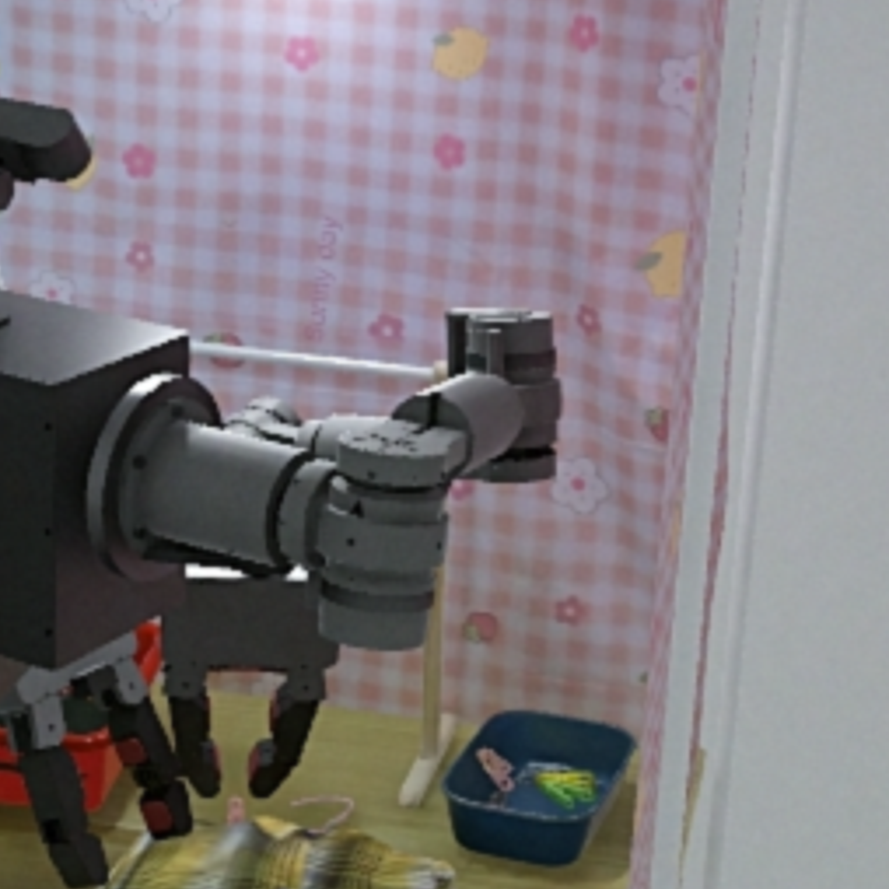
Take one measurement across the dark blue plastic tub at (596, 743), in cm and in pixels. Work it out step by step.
Actual size ≈ 18.0 cm
Edge pixels: (448, 769), (612, 802)
Apparent size = √((612 − 448)² + (802 − 769)²) = 167 px
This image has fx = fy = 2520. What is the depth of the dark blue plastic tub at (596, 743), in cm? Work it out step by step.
Depth = focal length × actual size / apparent size = 2520 × 18.0 / 167 = 271.6 cm
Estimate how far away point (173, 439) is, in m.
1.966
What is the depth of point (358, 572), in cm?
188.2
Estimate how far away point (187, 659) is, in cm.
248.5
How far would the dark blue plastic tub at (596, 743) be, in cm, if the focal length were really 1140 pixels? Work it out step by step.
Depth = focal length × actual size / apparent size = 1140 × 18.0 / 167 = 122.9 cm
